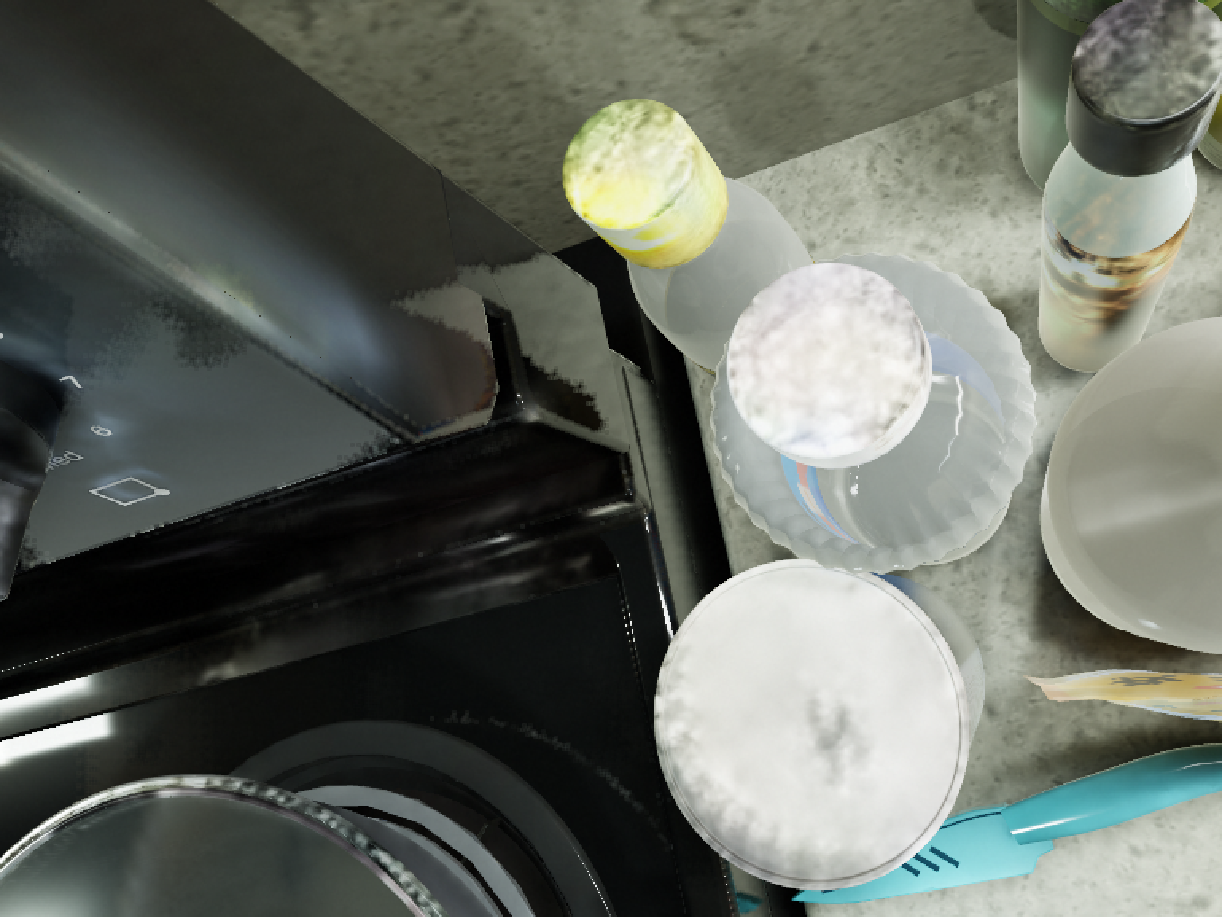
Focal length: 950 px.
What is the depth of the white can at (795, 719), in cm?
25.6
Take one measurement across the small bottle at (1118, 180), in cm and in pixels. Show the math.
Physical span ~ 3.7 cm
Edge pixels: (1054, 165), (1196, 200)
Span in pixels = sqrt((1196 - 1054)**2 + (200 - 165)**2) = 146 px
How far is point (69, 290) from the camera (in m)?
0.165
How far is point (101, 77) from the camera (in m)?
0.162
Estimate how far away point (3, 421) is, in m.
0.177
